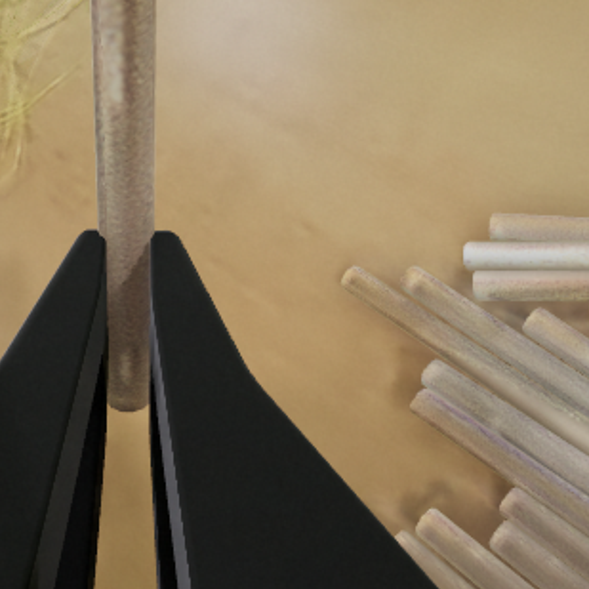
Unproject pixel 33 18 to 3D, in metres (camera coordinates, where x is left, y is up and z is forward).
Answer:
(0.096, 0.102, 0.307)

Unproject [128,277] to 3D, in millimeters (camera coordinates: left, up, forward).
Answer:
(20, 2, 105)

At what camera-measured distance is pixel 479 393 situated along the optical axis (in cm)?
21.0

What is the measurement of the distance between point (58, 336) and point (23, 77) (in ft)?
0.806

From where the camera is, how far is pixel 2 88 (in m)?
0.301

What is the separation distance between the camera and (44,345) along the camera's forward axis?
0.079m

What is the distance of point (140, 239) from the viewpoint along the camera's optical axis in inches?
4.03

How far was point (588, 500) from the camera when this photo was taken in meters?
0.199

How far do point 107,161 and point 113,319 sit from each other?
0.076 feet

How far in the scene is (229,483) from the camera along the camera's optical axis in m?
0.065

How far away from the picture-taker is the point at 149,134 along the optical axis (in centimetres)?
9.5

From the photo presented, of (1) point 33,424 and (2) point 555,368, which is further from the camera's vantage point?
(2) point 555,368

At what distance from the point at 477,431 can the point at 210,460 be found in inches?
5.85

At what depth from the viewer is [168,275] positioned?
9.5 cm

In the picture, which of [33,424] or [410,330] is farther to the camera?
[410,330]
